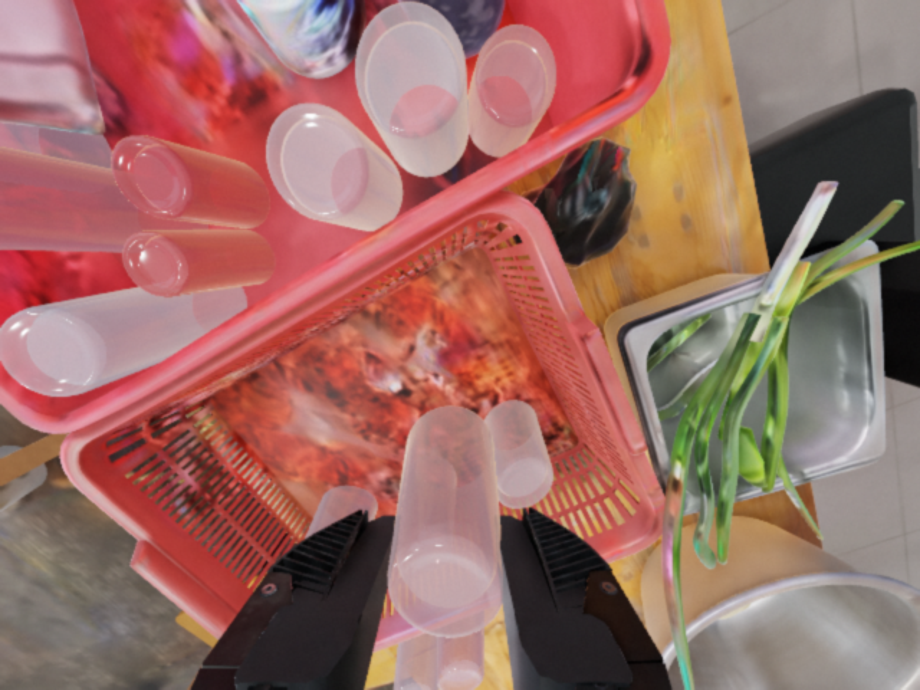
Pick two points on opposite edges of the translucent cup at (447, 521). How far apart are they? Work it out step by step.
Actual span ≈ 4.7 cm
Opposite edges: (395, 521), (499, 521)
Span in pixels = 499 - 395 = 104 px
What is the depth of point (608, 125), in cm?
16.5
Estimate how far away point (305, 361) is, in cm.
32.2
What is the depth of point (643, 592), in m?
0.395
